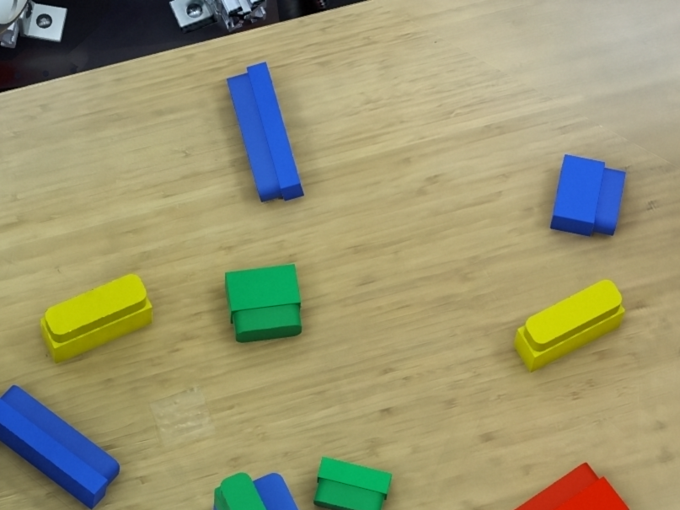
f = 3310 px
the green block at (x=268, y=310) aperture needed (meters): 0.07
the yellow block at (x=550, y=329) observed depth (meters): 2.95
the short blue block at (x=579, y=213) z-depth (meters): 3.02
the short blue block at (x=579, y=213) width estimate (meters): 0.06
depth at the long blue block at (x=23, y=424) (meters): 2.91
